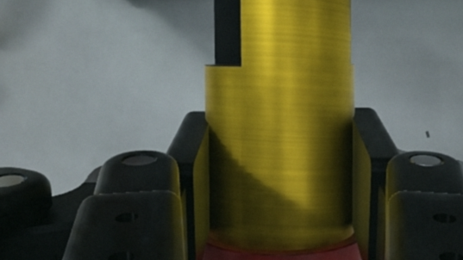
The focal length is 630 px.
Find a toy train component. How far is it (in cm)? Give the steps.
Pixel: (282, 121)
Endpoints: (204, 90), (354, 90)
Size in the image = 354 - 204 = 150 px
Actual size ~ 3.0 cm
Depth = focal length * actual size / size in the image = 630 * 3.0 / 150 = 12.6 cm
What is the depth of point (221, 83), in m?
0.124
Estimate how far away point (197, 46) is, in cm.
29.0
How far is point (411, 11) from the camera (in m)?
0.264
